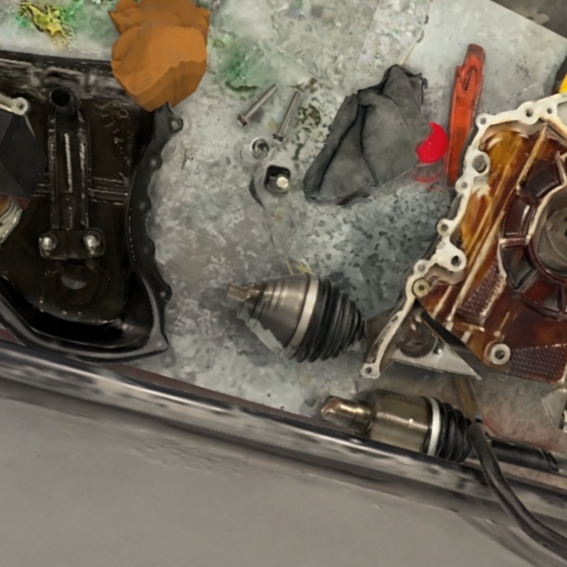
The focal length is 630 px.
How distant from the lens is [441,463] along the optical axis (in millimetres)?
683

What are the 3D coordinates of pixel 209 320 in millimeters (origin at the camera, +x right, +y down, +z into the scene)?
(-90, 45, 789)

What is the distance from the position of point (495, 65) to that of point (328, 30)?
0.223 m

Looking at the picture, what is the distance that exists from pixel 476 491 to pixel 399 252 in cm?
30.4

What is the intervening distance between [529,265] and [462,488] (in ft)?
0.851

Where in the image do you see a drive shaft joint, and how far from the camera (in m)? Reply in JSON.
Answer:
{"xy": [271, 308], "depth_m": 0.713}

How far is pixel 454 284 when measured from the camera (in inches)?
27.27

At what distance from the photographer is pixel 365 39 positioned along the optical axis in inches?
30.37

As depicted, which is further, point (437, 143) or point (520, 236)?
point (437, 143)

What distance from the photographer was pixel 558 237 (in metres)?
0.713

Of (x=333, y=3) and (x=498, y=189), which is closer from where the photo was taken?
(x=498, y=189)

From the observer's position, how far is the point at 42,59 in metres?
0.680

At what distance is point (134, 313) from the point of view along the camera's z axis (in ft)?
2.455

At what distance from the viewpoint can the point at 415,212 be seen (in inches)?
31.84

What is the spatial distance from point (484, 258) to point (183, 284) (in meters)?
0.356

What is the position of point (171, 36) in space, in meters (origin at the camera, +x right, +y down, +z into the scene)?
(-0.110, -0.246, 0.642)

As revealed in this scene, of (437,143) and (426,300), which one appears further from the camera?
(437,143)

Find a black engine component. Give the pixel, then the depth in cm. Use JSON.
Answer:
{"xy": [74, 265], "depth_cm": 72.2}

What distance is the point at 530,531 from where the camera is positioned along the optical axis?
611 millimetres
